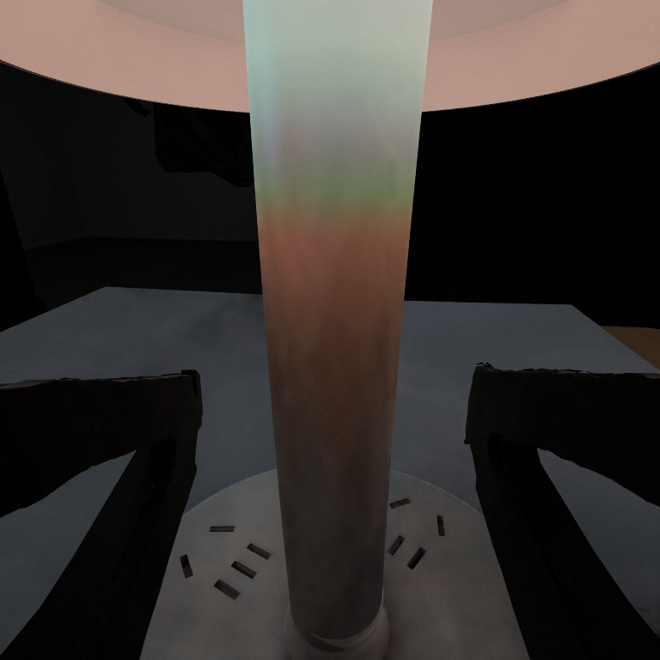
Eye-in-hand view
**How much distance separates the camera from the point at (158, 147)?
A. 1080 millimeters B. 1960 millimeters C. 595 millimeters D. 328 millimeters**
D.

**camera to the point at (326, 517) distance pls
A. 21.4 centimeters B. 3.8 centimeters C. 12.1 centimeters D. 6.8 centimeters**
D.

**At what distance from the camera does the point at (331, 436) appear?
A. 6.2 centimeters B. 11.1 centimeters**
A.

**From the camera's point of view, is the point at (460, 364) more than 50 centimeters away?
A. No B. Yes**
A.

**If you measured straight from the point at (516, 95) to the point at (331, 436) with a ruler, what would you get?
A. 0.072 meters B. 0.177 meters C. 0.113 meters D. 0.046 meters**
A.

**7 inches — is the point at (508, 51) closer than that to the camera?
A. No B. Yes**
B.

